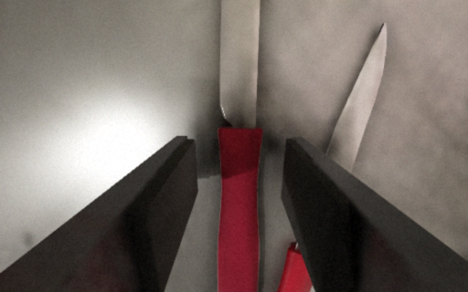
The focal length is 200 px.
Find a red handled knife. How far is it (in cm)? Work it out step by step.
Location: (239, 156)
Edge pixels: (219, 146), (261, 146)
Span in pixels = 261 - 219 = 42 px
Physical span ~ 1.7 cm
Distance = focal length * physical span / span in pixels = 200 * 1.7 / 42 = 8.1 cm
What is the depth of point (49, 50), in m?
0.073
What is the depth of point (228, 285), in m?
0.094
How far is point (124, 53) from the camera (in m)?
0.074
